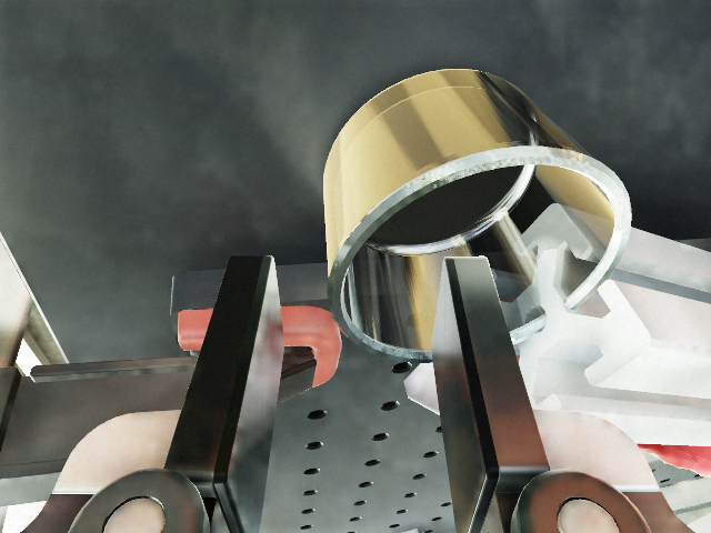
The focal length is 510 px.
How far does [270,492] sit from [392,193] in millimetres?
182

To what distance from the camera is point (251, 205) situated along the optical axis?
0.118 metres

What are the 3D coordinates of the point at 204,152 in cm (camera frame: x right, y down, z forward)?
(-3.1, -2.3, 10.5)

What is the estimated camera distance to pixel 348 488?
0.232 m

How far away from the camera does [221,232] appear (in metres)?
0.122

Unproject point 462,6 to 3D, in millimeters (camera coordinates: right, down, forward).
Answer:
(19, -47, 92)

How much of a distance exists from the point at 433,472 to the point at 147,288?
0.541 ft

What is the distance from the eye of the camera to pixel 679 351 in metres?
0.094

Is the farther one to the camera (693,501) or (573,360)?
(693,501)

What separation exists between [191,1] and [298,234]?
0.057 metres

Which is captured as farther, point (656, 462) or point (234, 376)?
point (656, 462)

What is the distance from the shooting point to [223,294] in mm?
73

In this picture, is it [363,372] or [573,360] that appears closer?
[573,360]

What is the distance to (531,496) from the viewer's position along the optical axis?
0.156ft

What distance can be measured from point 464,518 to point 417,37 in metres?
0.080

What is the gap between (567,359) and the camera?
0.376 ft

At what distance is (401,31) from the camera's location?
0.094 m
